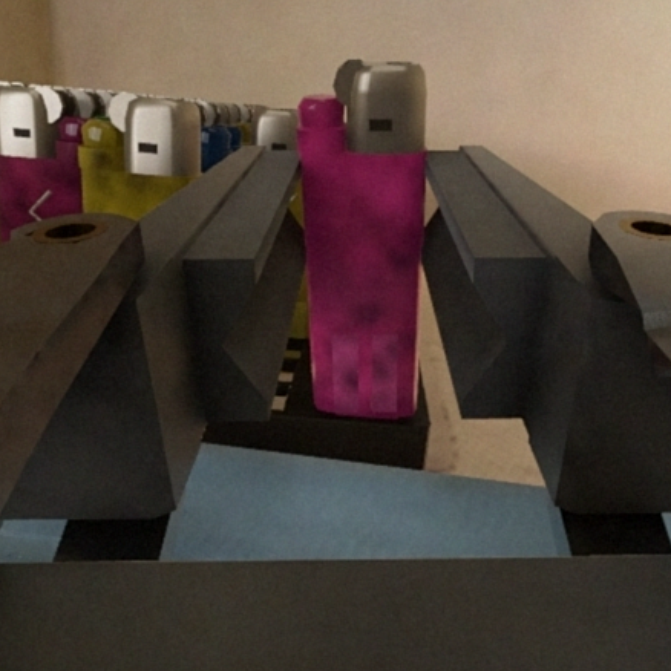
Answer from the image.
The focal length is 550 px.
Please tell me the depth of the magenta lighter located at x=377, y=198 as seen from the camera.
3.9 inches
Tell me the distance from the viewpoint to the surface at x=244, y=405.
2.6 inches
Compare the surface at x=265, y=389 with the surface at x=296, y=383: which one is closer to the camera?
The surface at x=265, y=389
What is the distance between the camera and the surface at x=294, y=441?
5.0 inches
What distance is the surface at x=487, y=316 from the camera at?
2.7 inches
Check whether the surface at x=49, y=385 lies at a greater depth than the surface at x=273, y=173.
No
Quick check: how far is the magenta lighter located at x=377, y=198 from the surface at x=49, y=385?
3.0 inches
